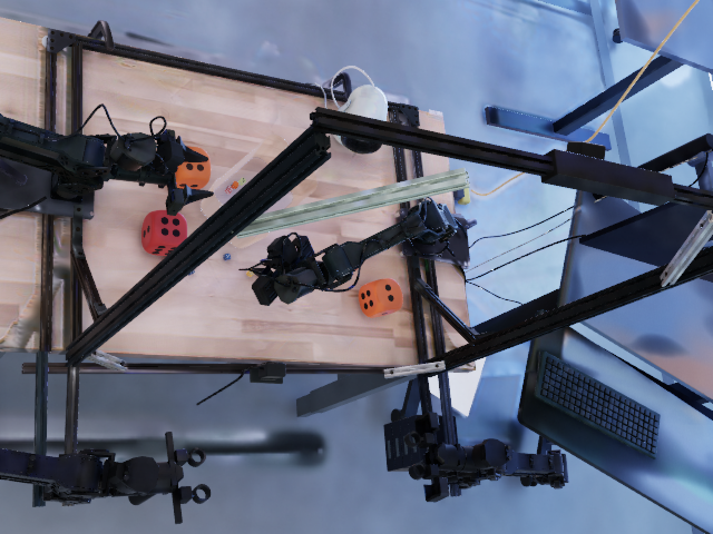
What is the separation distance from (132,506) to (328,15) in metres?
2.057

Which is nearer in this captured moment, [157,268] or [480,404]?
[157,268]

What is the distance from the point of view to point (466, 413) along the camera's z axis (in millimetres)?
3423

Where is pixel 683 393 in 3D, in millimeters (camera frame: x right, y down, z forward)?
(1002, 387, 2831)

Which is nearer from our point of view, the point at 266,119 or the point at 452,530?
the point at 266,119

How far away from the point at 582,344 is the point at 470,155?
1.555 m

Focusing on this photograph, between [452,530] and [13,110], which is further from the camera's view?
[452,530]

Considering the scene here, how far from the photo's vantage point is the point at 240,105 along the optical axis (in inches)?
89.89

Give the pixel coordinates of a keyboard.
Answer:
(584, 405)

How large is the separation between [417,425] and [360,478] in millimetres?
1118

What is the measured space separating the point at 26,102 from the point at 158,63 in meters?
0.339

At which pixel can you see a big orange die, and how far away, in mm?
(380, 296), 2222 mm

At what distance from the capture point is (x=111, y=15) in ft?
10.413

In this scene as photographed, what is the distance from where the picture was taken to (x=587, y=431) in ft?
8.067

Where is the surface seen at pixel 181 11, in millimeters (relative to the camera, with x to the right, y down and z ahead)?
(-632, -921, 3329)

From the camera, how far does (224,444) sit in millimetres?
2893

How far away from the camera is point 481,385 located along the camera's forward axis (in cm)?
350.7

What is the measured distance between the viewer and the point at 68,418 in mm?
1815

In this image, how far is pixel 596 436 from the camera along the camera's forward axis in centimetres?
246.9
